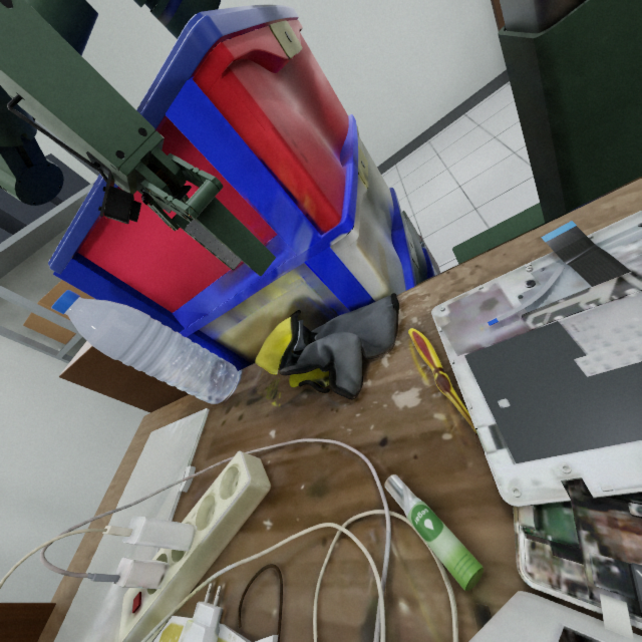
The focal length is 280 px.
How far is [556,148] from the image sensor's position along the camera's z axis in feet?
1.395

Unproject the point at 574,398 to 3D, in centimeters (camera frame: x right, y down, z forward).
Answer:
(17.5, 5.4, 19.4)

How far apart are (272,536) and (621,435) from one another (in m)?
0.324

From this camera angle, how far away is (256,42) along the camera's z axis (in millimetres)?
312

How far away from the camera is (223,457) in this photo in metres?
0.449

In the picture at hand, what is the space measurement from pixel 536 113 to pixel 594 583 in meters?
0.567

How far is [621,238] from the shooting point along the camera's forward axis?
0.774ft

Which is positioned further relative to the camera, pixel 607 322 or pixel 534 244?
pixel 534 244

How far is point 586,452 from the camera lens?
0.175 m

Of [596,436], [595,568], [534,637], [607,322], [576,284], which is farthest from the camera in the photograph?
[576,284]

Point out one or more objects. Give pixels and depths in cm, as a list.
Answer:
- red drawer [275,101]: 33.0 cm
- pale lilac cord [387,527]: 23.2 cm
- white phone charger [207,618]: 28.5 cm
- clear water bottle [133,344]: 43.8 cm

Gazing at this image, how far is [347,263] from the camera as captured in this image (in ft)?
1.326

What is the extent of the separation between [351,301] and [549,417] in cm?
30.0

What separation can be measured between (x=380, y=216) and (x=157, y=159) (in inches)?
20.74

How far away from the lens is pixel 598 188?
17.82 inches

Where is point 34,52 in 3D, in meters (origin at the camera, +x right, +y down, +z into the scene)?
(-0.170, -0.159, 0.166)

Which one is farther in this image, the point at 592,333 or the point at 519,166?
the point at 519,166

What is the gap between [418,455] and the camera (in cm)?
26.1
